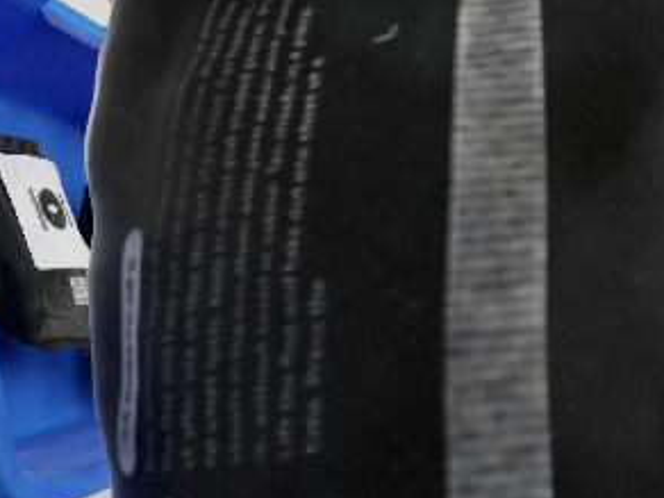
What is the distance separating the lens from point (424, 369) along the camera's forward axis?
0.078 metres

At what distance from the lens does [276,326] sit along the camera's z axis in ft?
0.273

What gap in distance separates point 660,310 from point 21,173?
461 millimetres

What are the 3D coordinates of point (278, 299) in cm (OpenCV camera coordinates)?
(-0.5, 0.4, 8.3)

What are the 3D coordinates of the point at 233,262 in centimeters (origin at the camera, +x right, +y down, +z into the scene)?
(-0.9, 0.1, 8.6)

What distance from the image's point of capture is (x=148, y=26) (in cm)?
10.3

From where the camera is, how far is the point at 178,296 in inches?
3.47

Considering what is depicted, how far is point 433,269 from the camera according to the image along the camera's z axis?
3.14 inches

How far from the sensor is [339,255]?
8.2cm

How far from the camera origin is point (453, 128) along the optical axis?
0.084 metres

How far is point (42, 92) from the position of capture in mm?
562

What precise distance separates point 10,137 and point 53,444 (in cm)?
17.2

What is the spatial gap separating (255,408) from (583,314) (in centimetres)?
2.9

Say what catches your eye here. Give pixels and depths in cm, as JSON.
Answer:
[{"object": "black packet", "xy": [451, 342], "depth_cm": 7.8}]

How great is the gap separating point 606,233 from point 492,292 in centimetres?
1.1
